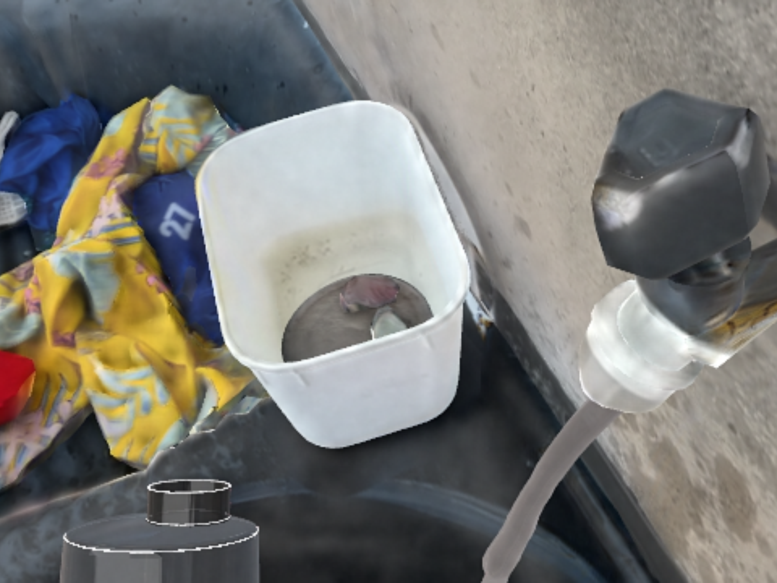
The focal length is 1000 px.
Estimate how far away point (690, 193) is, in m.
0.163
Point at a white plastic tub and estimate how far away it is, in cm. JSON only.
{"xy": [272, 224], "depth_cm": 63.1}
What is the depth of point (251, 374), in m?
0.724
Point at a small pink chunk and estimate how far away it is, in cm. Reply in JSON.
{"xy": [360, 295], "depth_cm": 61.5}
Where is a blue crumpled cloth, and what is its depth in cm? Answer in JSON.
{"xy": [47, 146], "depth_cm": 83.8}
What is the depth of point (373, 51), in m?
0.629
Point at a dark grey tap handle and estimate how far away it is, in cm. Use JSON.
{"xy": [670, 217], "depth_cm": 16.6}
